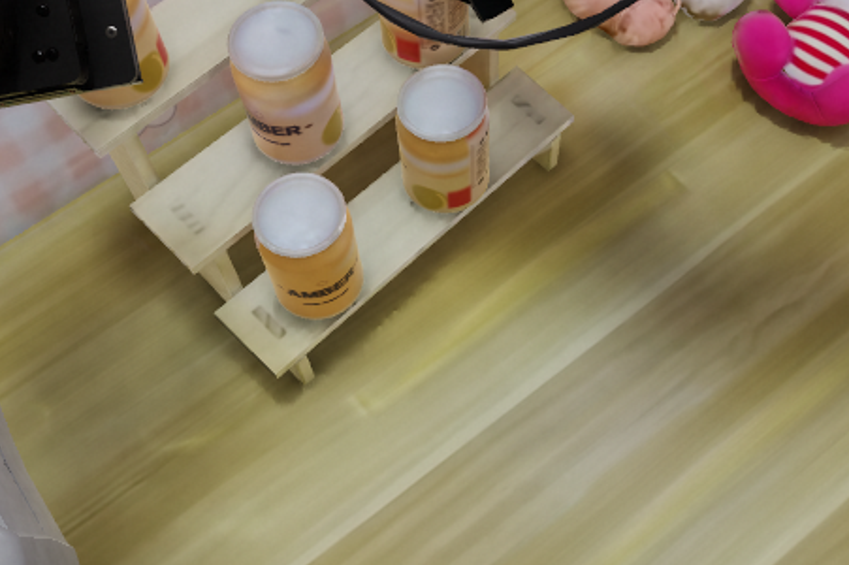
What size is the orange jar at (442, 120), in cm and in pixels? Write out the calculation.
Real span: about 10.8 cm
Endpoints: (442, 64), (442, 212)
Apparent span = 212 - 64 = 148 px
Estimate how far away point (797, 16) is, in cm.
80.9
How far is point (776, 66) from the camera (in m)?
0.778
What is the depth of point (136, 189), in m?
0.751
